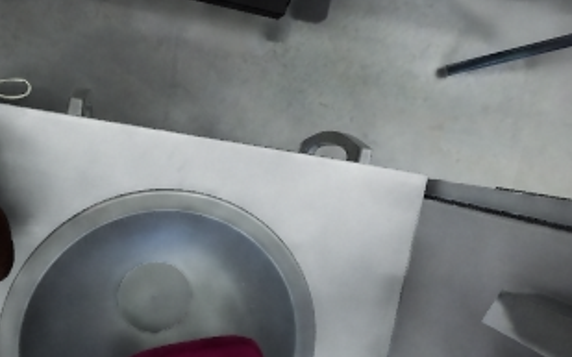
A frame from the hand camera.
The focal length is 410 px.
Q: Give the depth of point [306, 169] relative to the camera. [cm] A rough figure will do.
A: approximately 22 cm
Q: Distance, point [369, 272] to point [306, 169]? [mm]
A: approximately 68 mm
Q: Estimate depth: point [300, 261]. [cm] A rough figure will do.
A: approximately 23 cm
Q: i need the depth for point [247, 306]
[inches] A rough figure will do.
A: approximately 10 in
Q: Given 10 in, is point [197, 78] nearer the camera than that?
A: no
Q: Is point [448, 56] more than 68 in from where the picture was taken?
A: no
